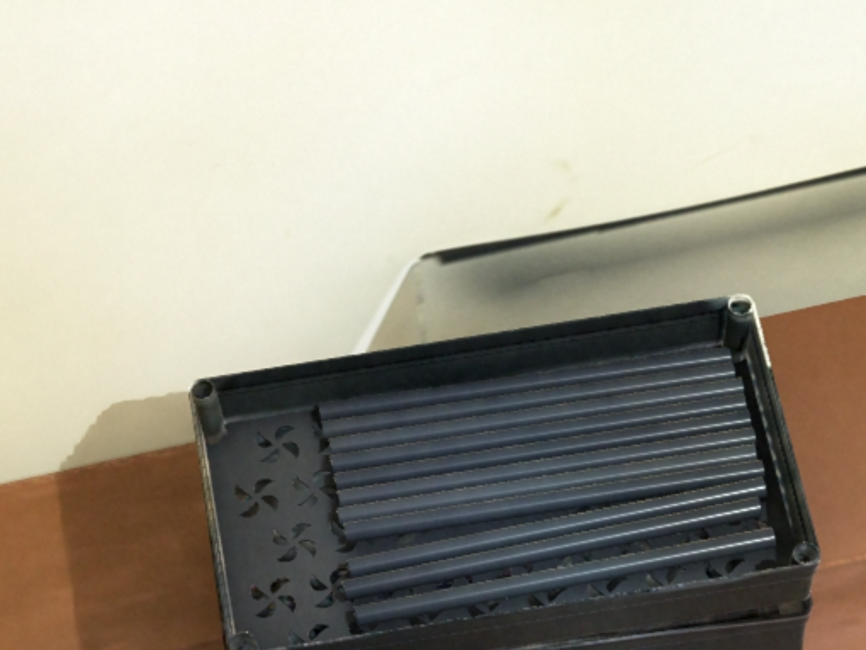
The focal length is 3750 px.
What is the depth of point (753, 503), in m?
2.25
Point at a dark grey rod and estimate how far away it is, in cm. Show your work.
Pixel: (685, 555)
Edges: (355, 617), (775, 536)
Size in pixels = sqrt((775 - 355)^2 + (617 - 536)^2) = 428 px
True size ≈ 25.6 cm
Distance from the camera = focal length * true size / size in pixels = 3750 * 25.6 / 428 = 224.3 cm
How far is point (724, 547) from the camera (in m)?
2.23
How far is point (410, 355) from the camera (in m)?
2.29
